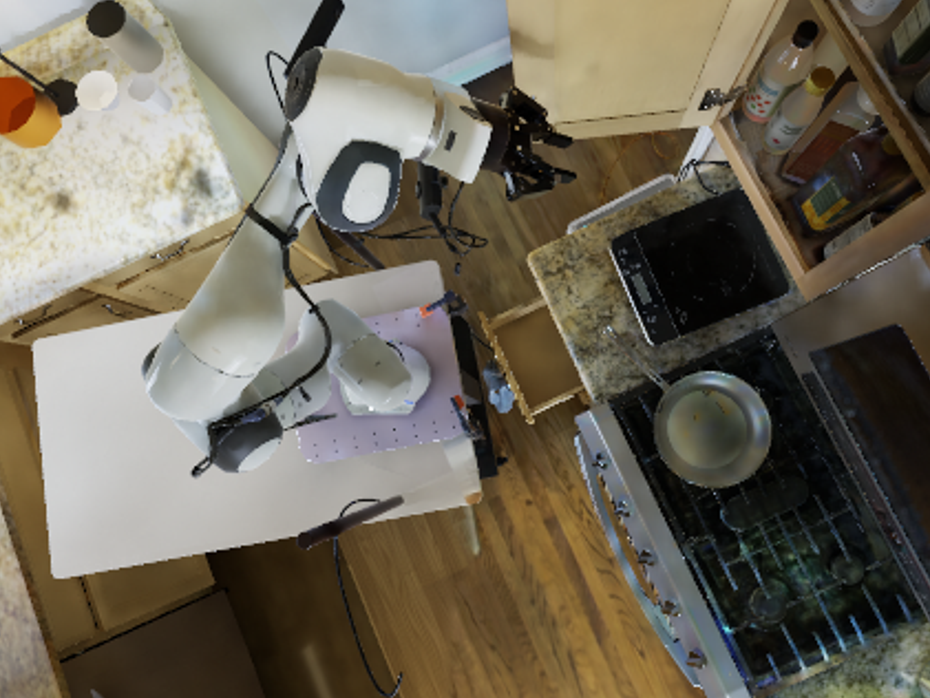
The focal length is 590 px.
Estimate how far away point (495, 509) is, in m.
2.345
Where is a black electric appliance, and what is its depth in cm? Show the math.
Location: (670, 259)
Endpoints: (627, 295), (768, 238)
Apparent span = sqrt((768 - 627)^2 + (295 - 238)^2) = 152 px
Physical span: about 36.2 cm
Depth = focal length * physical span / apparent span = 590 * 36.2 / 152 = 140.5 cm
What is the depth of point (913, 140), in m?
0.666
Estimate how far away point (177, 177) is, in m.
1.620
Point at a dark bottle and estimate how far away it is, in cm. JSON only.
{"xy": [924, 40], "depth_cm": 60.9}
